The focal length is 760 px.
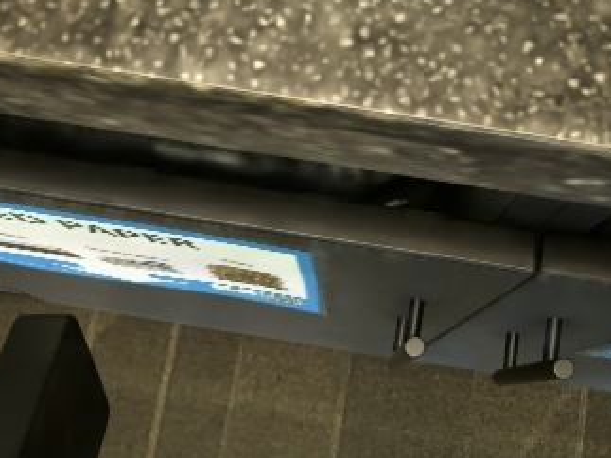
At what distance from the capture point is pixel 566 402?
0.962 m

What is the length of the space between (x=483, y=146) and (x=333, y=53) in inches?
1.39

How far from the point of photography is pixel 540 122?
0.145 meters

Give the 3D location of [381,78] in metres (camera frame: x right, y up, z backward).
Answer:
(0.015, 0.029, -0.149)

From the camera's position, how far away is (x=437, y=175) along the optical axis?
6.86 inches

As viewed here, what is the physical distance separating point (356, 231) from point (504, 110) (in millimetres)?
182

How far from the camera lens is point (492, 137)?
0.147 meters

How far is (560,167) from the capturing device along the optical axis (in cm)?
15.6

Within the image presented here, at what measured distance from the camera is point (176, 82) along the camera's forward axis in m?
0.150

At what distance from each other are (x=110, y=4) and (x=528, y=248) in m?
0.221

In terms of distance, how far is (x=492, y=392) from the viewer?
96.9cm

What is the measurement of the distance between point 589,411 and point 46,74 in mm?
943

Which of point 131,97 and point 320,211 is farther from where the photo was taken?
point 320,211

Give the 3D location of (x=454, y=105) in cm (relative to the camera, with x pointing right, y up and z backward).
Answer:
(2.9, 2.4, -14.7)

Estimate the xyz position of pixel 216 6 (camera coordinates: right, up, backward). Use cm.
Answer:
(-1.7, 4.4, -15.3)

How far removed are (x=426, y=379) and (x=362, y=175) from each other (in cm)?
67.2

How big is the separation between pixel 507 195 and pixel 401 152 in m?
0.158

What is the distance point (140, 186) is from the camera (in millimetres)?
334

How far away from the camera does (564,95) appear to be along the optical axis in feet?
0.480
